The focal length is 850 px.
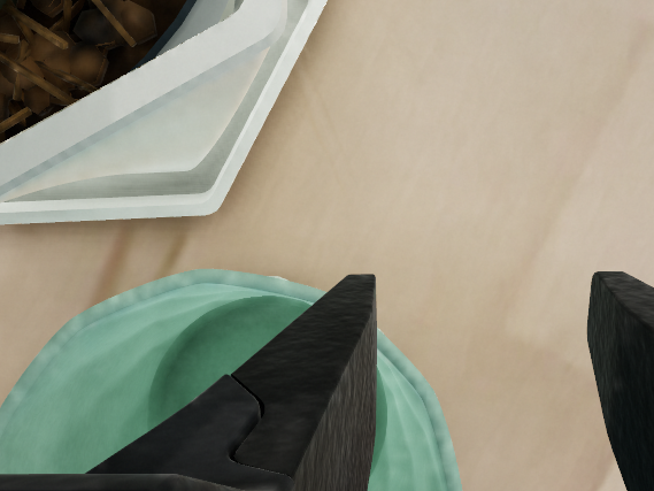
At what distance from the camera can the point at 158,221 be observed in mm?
251

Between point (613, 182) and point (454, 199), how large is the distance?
4.7 centimetres

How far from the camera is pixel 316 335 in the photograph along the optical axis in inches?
3.40

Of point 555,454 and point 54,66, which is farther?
point 555,454

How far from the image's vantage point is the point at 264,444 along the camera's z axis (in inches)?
2.54

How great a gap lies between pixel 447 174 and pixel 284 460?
19.4 cm

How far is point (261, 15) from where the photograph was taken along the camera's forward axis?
12.0 centimetres

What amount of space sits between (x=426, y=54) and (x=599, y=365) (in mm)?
163

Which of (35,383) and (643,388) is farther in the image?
(35,383)

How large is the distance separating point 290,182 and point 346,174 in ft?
0.055

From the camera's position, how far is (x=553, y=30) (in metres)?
0.248

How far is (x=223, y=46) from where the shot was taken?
120 millimetres

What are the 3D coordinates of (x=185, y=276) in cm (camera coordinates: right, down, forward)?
(-2.5, 0.5, 14.9)

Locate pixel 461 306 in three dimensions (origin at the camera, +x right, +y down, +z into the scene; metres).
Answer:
(0.040, 0.018, 0.248)

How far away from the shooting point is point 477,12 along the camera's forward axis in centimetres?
24.9

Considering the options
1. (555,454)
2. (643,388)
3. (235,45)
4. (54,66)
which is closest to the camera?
(643,388)

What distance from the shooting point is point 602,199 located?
24.7cm

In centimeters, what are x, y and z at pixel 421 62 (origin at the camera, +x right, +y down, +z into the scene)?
(2.8, -5.4, 24.9)

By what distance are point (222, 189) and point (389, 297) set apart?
0.194 ft

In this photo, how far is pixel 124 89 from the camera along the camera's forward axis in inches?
4.76

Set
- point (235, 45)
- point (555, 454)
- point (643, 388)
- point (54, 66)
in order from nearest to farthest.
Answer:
1. point (643, 388)
2. point (235, 45)
3. point (54, 66)
4. point (555, 454)

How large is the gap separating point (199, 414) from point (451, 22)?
202mm
